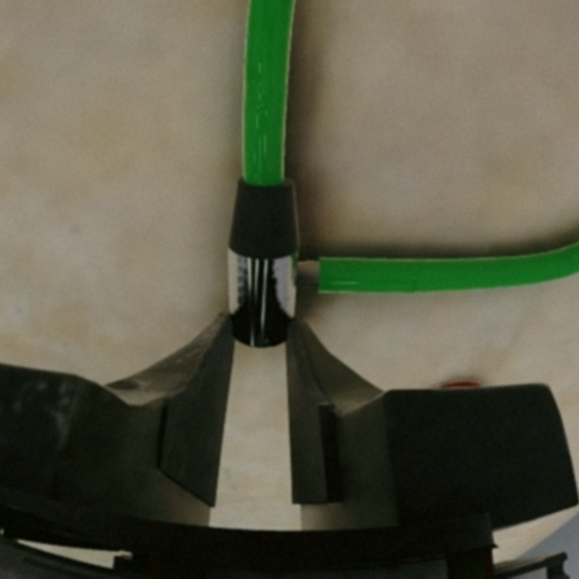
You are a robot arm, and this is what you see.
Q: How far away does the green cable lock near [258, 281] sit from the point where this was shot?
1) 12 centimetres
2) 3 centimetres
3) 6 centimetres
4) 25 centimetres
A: 1)
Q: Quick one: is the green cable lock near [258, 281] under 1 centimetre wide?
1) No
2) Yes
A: 1)
